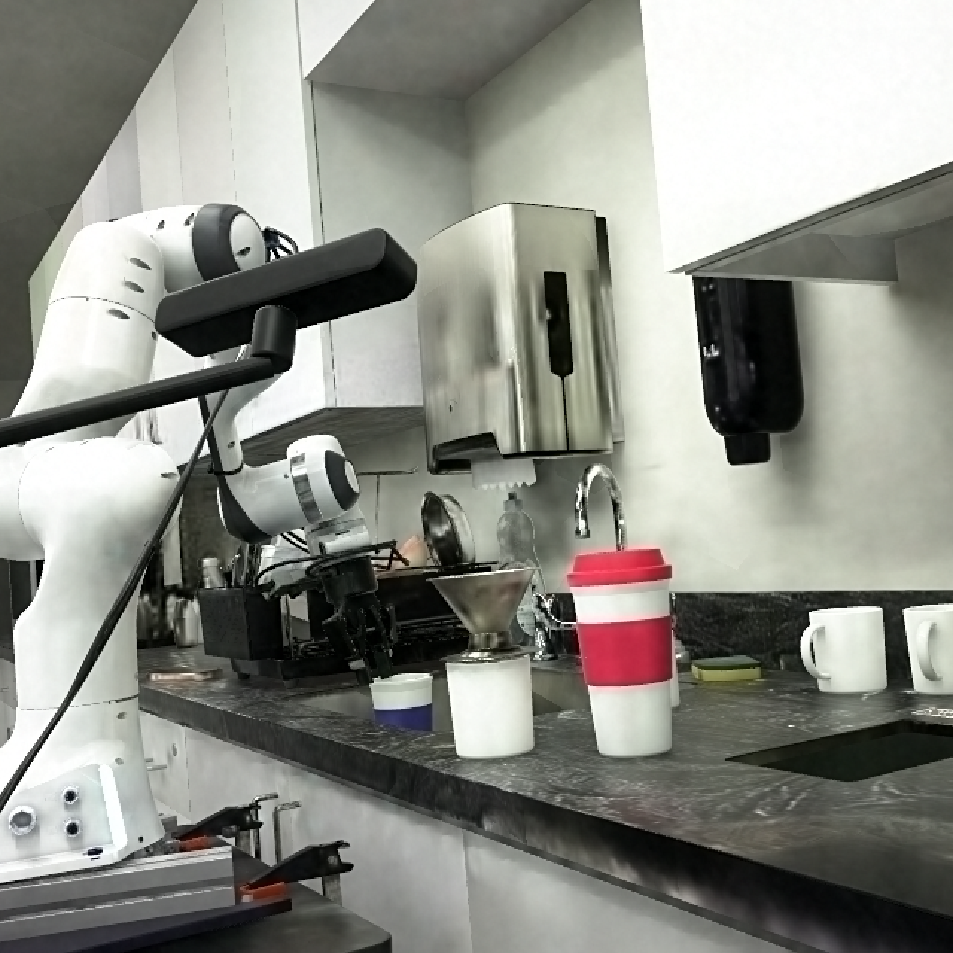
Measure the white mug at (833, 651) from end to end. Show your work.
Physical size ≈ 9.5 cm
Edge pixels: (801, 653), (884, 648)
Apparent size = √((884 - 801)² + (653 - 648)²) = 83 px
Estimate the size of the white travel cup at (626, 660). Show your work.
Physical size ≈ 15.2 cm
Edge pixels: (620, 583), (634, 757)
Apparent size = √((634 - 620)² + (757 - 583)²) = 175 px
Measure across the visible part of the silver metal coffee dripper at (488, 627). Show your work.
Physical size ≈ 8.1 cm
Edge pixels: (482, 572), (492, 660)
Apparent size = √((492 - 482)² + (660 - 572)²) = 89 px
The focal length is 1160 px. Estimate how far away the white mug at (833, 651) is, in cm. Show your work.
Depth = focal length × physical size / apparent size = 1160 × 9.5 / 83 = 132.8 cm
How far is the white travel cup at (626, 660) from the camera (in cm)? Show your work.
Depth = focal length × physical size / apparent size = 1160 × 15.2 / 175 = 100.8 cm
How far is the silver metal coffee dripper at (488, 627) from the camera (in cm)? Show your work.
Depth = focal length × physical size / apparent size = 1160 × 8.1 / 89 = 105.6 cm
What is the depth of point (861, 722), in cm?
108.8
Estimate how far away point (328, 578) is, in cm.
162.1
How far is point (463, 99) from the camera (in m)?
2.19
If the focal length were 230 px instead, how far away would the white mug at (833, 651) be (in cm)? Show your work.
Depth = focal length × physical size / apparent size = 230 × 9.5 / 83 = 26.3 cm
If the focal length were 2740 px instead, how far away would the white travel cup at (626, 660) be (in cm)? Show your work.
Depth = focal length × physical size / apparent size = 2740 × 15.2 / 175 = 238.0 cm
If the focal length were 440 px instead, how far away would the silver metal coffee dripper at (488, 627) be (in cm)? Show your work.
Depth = focal length × physical size / apparent size = 440 × 8.1 / 89 = 40.0 cm
